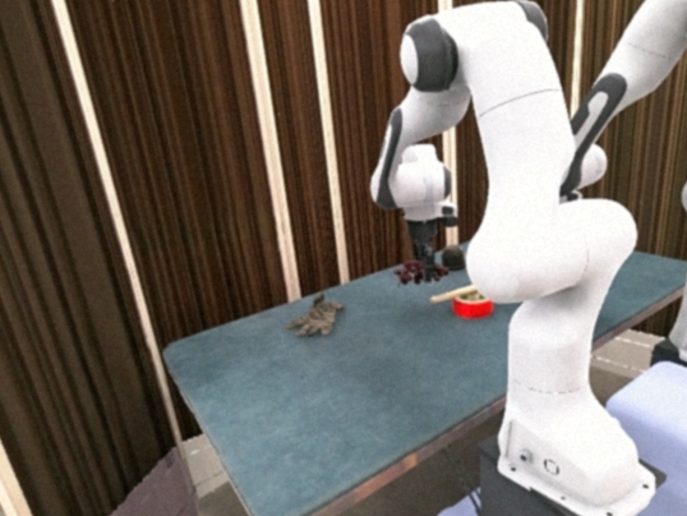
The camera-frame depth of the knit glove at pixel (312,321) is 124 centimeters.
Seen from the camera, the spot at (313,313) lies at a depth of 125 centimeters.
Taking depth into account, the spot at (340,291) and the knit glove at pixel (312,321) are 22 centimeters apart.
